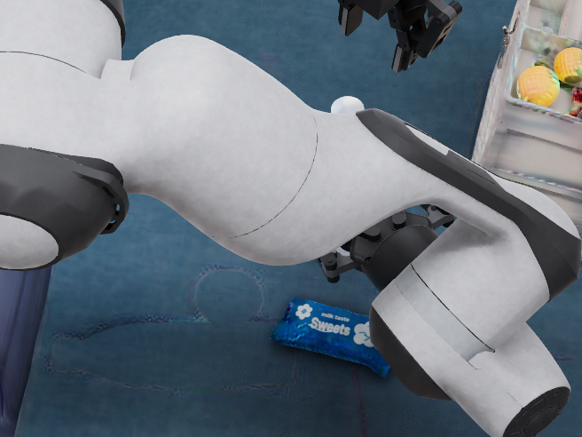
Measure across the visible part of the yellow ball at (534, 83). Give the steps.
True size ~ 3.9 cm
Edge pixels: (518, 79), (558, 91)
Apparent size = sqrt((558 - 518)**2 + (91 - 79)**2) = 42 px
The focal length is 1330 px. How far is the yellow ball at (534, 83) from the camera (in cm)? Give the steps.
Depth = focal length * true size / apparent size = 1330 * 3.9 / 42 = 123.5 cm
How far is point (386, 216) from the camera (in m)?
0.91
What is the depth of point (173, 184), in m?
0.82
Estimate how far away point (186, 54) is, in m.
0.81
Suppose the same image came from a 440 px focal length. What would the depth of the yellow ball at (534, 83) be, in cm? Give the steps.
Depth = focal length * true size / apparent size = 440 * 3.9 / 42 = 40.9 cm
